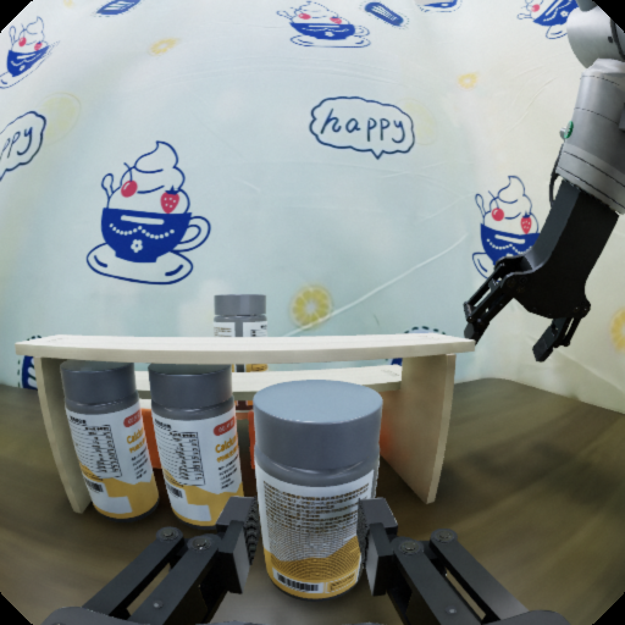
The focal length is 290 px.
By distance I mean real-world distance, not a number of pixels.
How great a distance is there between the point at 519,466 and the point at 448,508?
0.10 m

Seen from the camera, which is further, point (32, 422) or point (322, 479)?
point (32, 422)

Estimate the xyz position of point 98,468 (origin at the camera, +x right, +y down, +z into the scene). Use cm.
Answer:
(-12.9, 9.4, 12.2)

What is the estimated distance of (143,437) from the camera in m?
0.15

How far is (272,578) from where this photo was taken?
0.329 feet

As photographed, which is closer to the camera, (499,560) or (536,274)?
(499,560)

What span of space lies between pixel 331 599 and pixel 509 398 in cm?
40.1

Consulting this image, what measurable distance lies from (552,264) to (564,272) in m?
0.01

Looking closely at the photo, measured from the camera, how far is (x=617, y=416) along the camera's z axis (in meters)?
0.21

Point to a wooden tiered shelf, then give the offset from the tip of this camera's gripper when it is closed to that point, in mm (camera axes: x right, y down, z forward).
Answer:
[419,427], offset (79, 15, 107)

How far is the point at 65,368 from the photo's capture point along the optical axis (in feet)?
0.40

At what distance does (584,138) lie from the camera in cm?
9.1

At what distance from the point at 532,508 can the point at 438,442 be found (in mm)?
101

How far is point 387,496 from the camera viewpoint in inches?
7.23

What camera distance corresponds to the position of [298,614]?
0.272ft

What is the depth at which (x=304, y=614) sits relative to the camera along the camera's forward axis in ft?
0.27

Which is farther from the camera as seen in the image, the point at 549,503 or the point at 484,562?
the point at 549,503

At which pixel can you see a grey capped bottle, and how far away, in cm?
(208, 477), 14.0 cm

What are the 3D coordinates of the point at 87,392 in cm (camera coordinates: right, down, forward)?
(-12.5, 4.4, 12.2)
